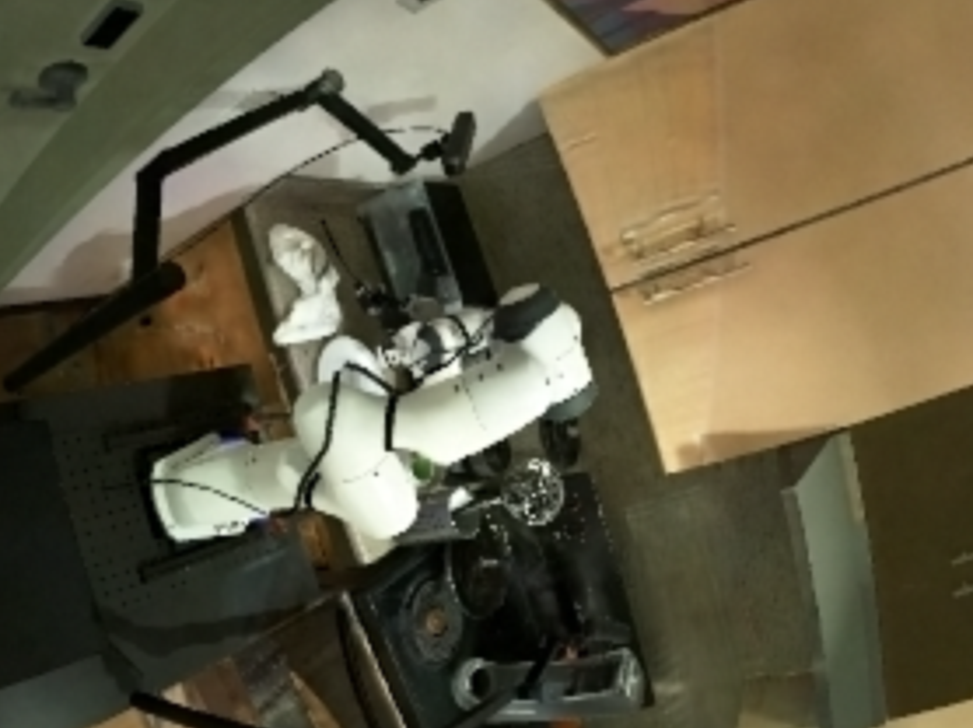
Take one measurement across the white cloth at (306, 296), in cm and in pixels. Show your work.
Actual size ≈ 23.2 cm
Opposite edges: (304, 231), (308, 339)
Size in the image = √((308 − 304)² + (339 − 231)²) = 108 px
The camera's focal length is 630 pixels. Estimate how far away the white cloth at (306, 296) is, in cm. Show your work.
Distance = focal length × actual size / size in the image = 630 × 23.2 / 108 = 135.3 cm
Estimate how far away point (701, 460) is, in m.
1.20
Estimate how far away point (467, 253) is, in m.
1.62
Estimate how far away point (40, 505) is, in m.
0.73
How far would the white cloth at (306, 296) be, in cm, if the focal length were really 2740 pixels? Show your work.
Distance = focal length × actual size / size in the image = 2740 × 23.2 / 108 = 588.6 cm
